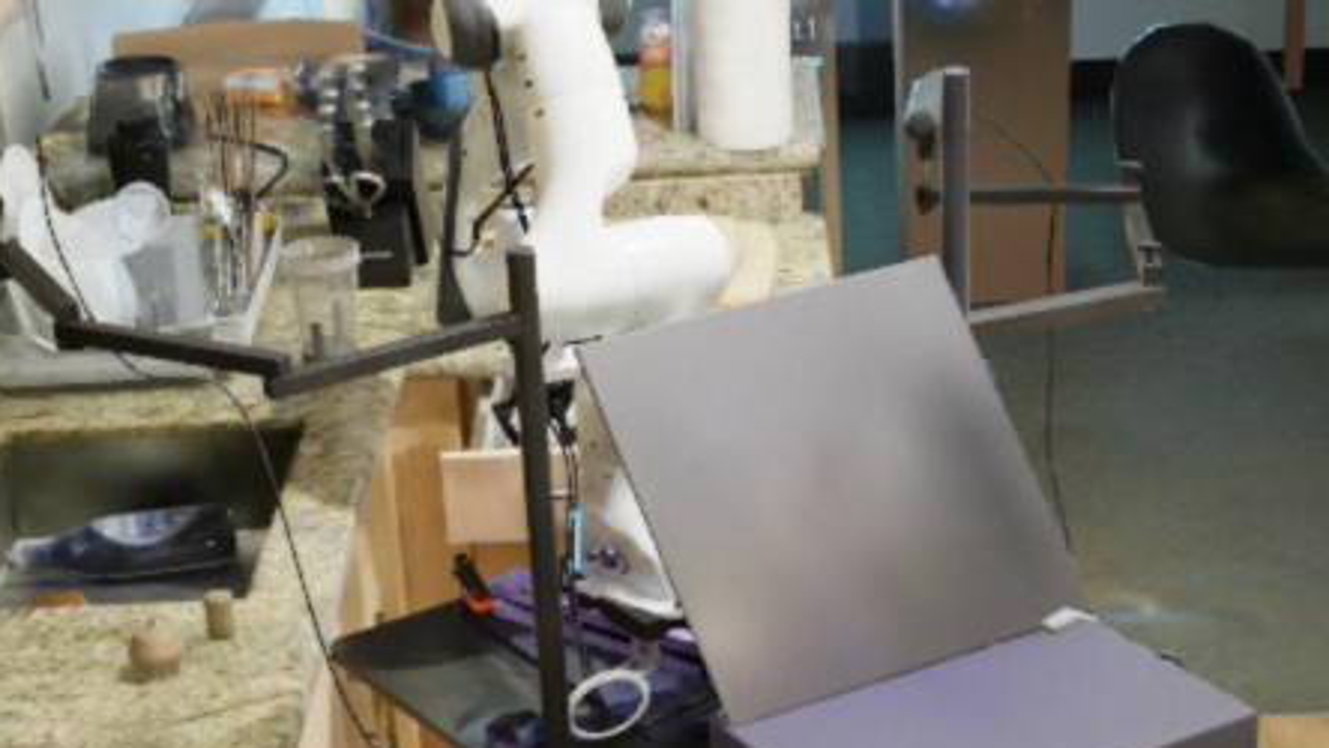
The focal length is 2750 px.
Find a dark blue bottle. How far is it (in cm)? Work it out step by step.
Location: (208, 531)
Opposite edges: (6, 559), (236, 531)
Apparent size = sqrt((236 - 6)**2 + (559 - 531)**2) = 232 px
Actual size ~ 28.3 cm
Distance = focal length * actual size / apparent size = 2750 * 28.3 / 232 = 335.5 cm
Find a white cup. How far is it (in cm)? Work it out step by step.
Location: (142, 195)
Opposite edges: (111, 212), (170, 212)
Apparent size = 170 - 111 = 59 px
Actual size ~ 7.5 cm
Distance = focal length * actual size / apparent size = 2750 * 7.5 / 59 = 349.6 cm
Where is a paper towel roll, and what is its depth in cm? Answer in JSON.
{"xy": [725, 109], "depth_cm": 389.0}
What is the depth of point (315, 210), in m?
3.994
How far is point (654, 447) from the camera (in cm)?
264.4
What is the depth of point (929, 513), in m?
2.717
